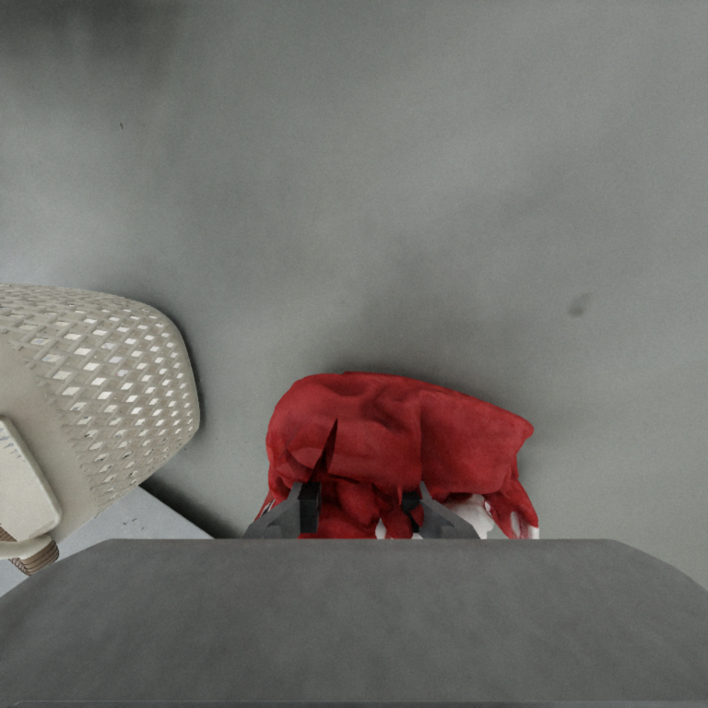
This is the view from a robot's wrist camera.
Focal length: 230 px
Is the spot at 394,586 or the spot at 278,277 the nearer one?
the spot at 394,586
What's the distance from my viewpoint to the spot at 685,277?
around 4.5 inches
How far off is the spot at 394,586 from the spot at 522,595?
around 1.4 inches
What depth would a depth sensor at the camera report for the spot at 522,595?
around 2.5 inches
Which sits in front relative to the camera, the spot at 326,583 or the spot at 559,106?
the spot at 326,583
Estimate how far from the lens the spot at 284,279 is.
around 7.7 inches
